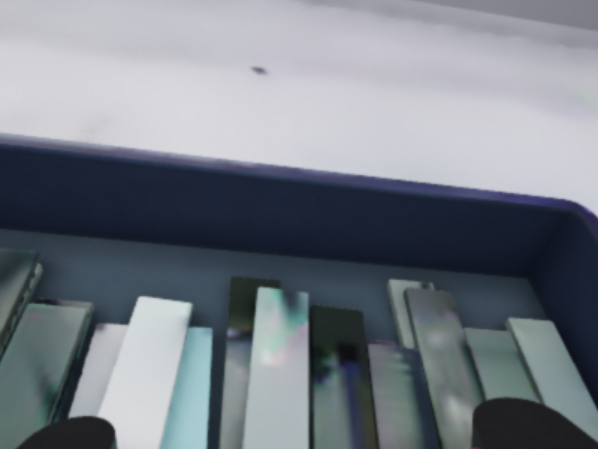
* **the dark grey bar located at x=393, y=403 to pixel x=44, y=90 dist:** 0.309 m
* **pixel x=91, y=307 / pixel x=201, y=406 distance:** 0.067 m
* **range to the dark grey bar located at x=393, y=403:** 0.201 m
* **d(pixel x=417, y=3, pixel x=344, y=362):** 0.558 m
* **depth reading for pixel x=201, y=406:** 0.190 m
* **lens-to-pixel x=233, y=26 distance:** 0.480 m
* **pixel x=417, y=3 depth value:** 0.632 m
